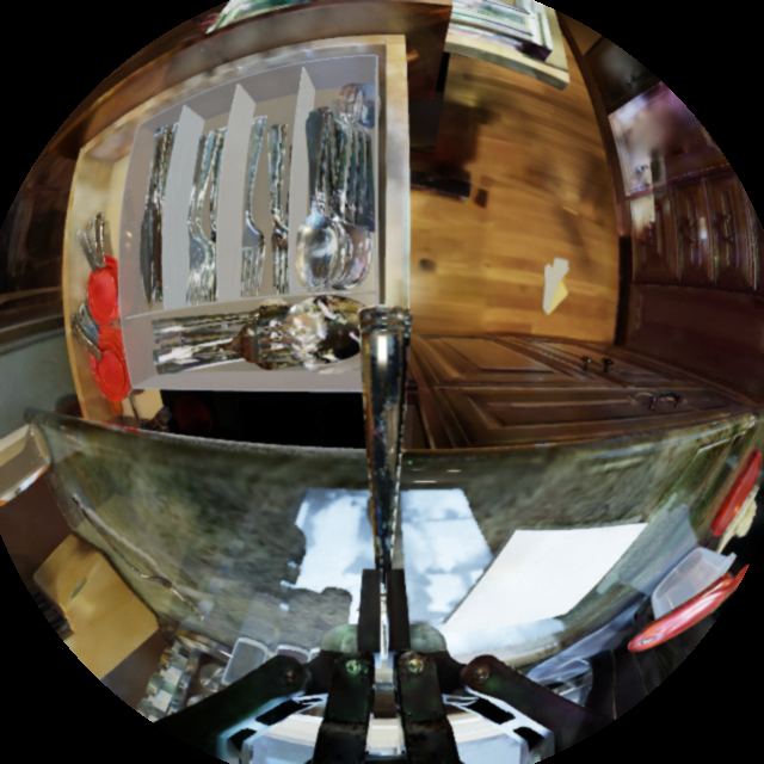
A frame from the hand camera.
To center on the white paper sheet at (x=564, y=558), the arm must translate right.
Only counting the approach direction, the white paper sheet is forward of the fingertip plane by 4.6cm.
